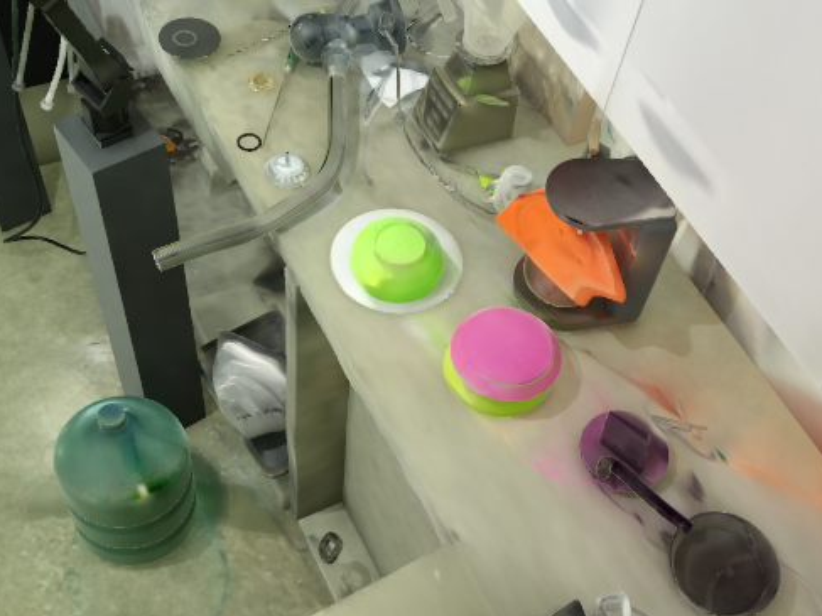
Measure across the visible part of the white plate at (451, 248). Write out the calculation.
Actual size ≈ 22.6 cm
Opposite edges: (329, 261), (462, 261)
Size in pixels = 462 - 329 = 133 px
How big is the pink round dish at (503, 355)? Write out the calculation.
Actual size ≈ 17.6 cm
Opposite edges: (450, 354), (561, 354)
Size in pixels = 561 - 450 = 111 px
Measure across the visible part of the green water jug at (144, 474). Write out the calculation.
Actual size ≈ 26.0 cm
Opposite edges: (65, 501), (190, 459)
Size in pixels = sqrt((190 - 65)^2 + (501 - 459)^2) = 132 px
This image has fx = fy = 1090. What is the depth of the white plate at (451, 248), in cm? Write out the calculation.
Depth = focal length * actual size / size in pixels = 1090 * 22.6 / 133 = 185.2 cm
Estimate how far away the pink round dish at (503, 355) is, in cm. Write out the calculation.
Depth = focal length * actual size / size in pixels = 1090 * 17.6 / 111 = 172.8 cm
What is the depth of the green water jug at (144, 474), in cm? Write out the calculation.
Depth = focal length * actual size / size in pixels = 1090 * 26.0 / 132 = 214.7 cm
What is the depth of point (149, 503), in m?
2.251
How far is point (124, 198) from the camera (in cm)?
195.9
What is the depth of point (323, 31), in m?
2.015
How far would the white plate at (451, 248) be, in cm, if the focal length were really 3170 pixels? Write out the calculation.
Depth = focal length * actual size / size in pixels = 3170 * 22.6 / 133 = 538.7 cm
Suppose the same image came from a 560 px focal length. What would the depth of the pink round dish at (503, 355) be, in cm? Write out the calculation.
Depth = focal length * actual size / size in pixels = 560 * 17.6 / 111 = 88.8 cm
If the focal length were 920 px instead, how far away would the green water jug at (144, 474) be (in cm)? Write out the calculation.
Depth = focal length * actual size / size in pixels = 920 * 26.0 / 132 = 181.2 cm
